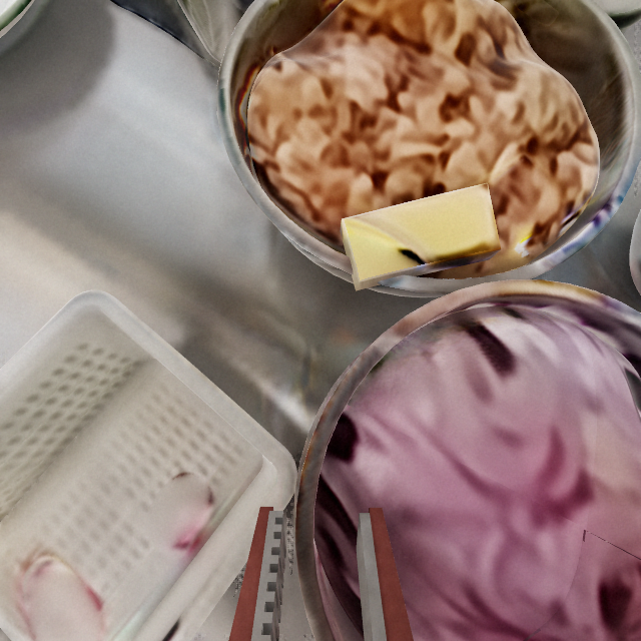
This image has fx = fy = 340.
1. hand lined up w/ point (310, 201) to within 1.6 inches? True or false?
false
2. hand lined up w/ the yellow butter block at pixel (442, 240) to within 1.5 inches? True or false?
false
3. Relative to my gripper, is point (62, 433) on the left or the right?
Hmm, left.
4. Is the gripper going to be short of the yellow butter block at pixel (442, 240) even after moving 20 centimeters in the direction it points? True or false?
false
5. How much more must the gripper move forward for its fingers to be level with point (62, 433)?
About 10.0 centimeters, forward only.
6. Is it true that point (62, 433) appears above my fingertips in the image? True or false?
True.
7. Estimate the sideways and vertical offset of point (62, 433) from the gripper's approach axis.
The sideways and vertical offset from the gripper's axis to point (62, 433) is 16.7 centimeters to the left and 6.1 centimeters down.
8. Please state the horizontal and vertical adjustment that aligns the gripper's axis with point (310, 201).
Move 0.5 centimeters to the left and 7.7 centimeters up.
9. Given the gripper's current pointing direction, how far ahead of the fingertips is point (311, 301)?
17.2 centimeters from the fingertips.
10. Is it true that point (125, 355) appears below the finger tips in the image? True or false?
False.
